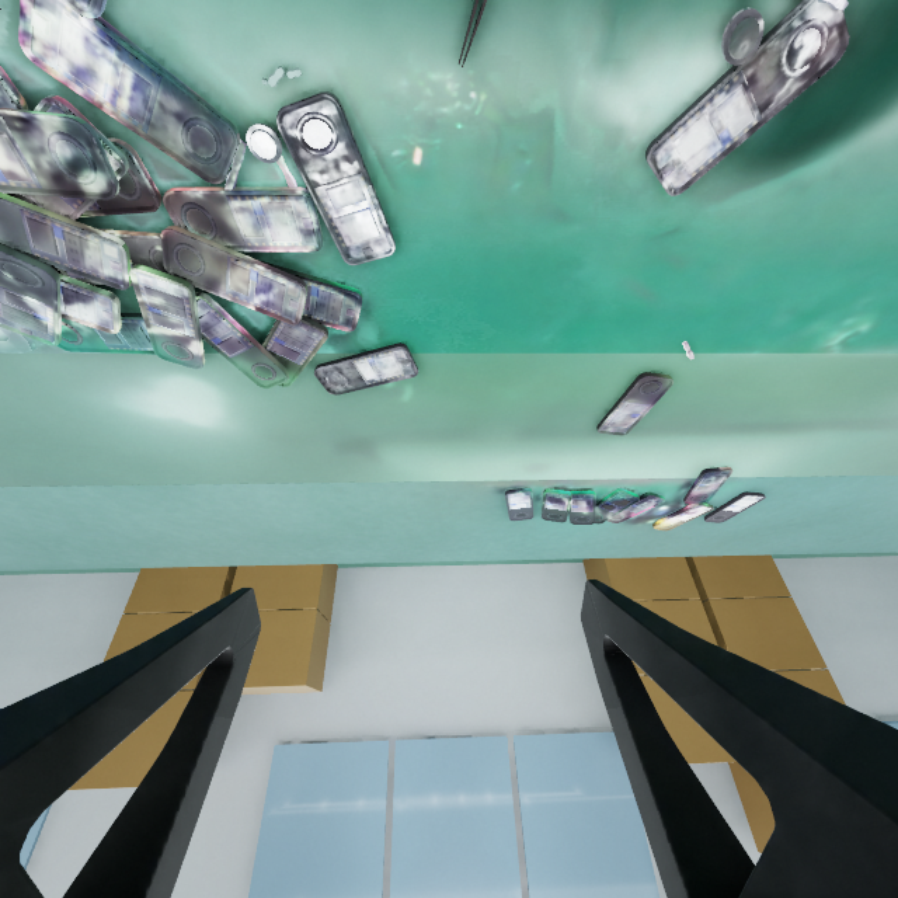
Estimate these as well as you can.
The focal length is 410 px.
<question>Checking: how far is point (x=0, y=132) from my camera right now?</question>
<answer>The camera is 255 millimeters from point (x=0, y=132).</answer>
<question>Tell me whether the jaws would still fall short of point (x=317, y=326) once pushed 200 millimeters along their axis. Yes or no?</question>
<answer>Yes.</answer>
<question>How far do the arm's fingertips sit from point (x=59, y=117)?</question>
<answer>Roughly 365 millimeters.</answer>
<question>For the fingers to point straight at point (x=0, y=132), how much horizontal and vertical travel is needed?</question>
<answer>Shift it 263 millimeters left and 168 millimeters up.</answer>
<question>Align with point (x=317, y=326): left or right?</question>
<answer>Easy: left.</answer>
<question>How far up or down in the gripper frame must the TCP shift to be aligned with point (x=317, y=326)?</question>
<answer>Move 43 millimeters up.</answer>
